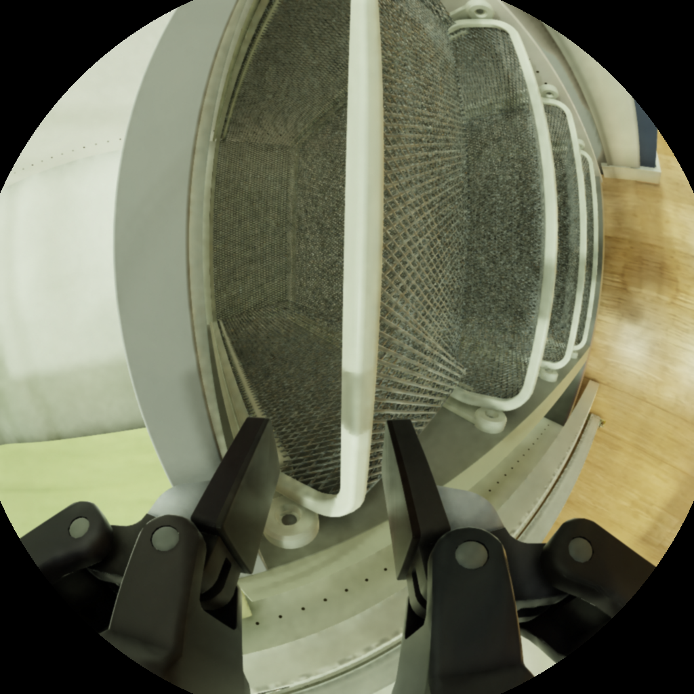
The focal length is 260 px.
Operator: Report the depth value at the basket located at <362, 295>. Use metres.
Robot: The depth is 0.07m.
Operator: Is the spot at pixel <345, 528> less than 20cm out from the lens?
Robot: Yes.
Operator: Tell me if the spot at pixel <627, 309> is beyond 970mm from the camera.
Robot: No.
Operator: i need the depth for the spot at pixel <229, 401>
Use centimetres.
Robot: Approximately 22cm.
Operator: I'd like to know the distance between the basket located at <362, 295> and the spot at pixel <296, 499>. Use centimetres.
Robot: It comes to 11cm.
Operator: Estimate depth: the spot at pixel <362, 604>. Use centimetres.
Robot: Around 22cm.
